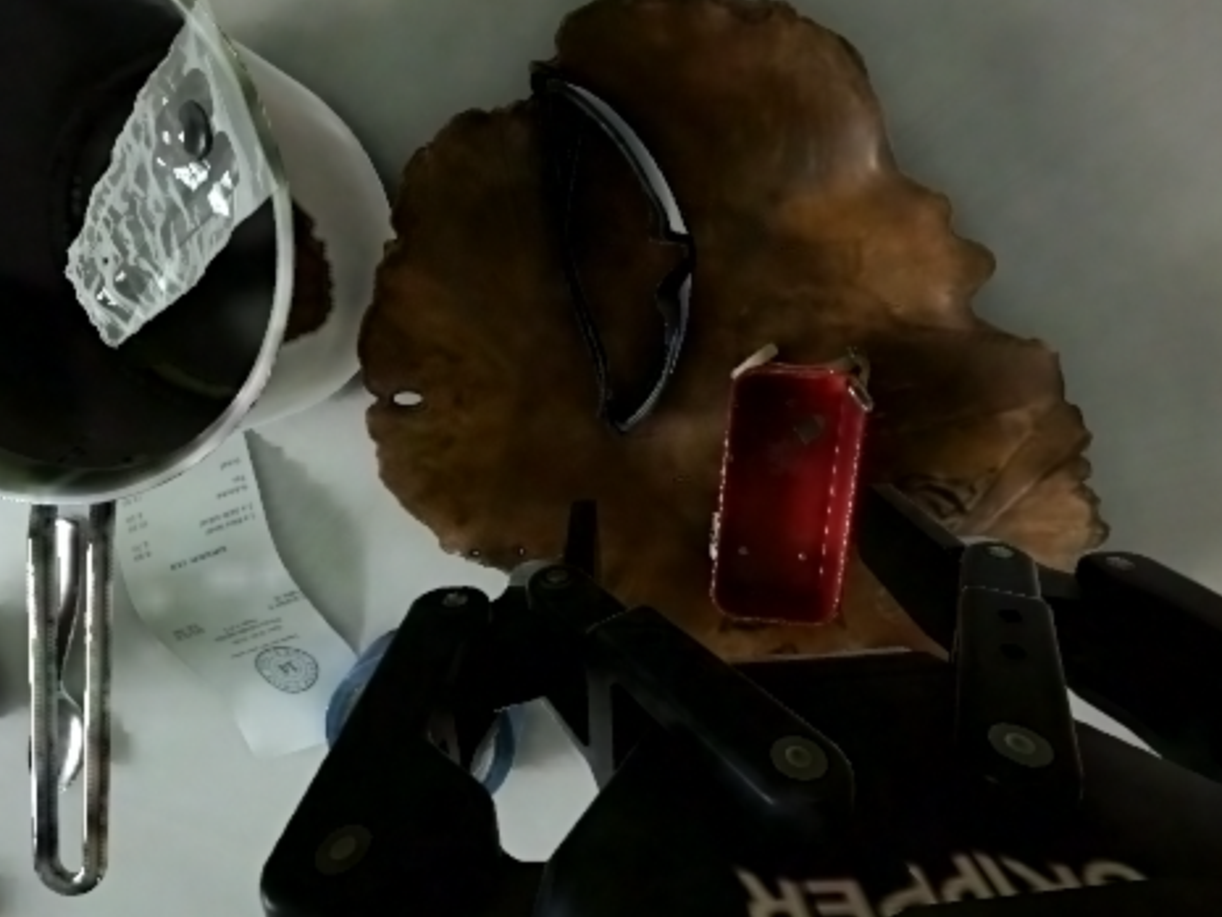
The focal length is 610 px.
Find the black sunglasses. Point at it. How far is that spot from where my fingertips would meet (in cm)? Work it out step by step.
Where the fingertips would meet: at (726, 514), depth: about 16.9 cm
Black sunglasses: at (663, 198), depth: about 21.1 cm
Ahead = object depth - fingertip depth = 21.1 - 16.9 = 4.2 cm
Right of the fingertips: about -1.3 cm
Down from the fingertips: about -10.4 cm
Distance = sqrt(ahead^2 + right^2 + down^2) = sqrt(4.2^2 + (-1.3)^2 + (-10.4)^2) = 11.3 cm
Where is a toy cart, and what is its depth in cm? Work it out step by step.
Pixel: (784, 545)
Edge pixels: (771, 622), (804, 365)
Apparent size = sqrt((804 - 771)^2 + (622 - 365)^2) = 259 px
Real size: about 10.1 cm
Distance = focal length * real size / apparent size = 610 * 10.1 / 259 = 23.8 cm
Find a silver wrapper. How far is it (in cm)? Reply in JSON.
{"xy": [222, 177], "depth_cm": 16.4}
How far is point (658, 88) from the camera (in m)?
0.222
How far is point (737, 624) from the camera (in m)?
0.273
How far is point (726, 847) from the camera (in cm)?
6.4
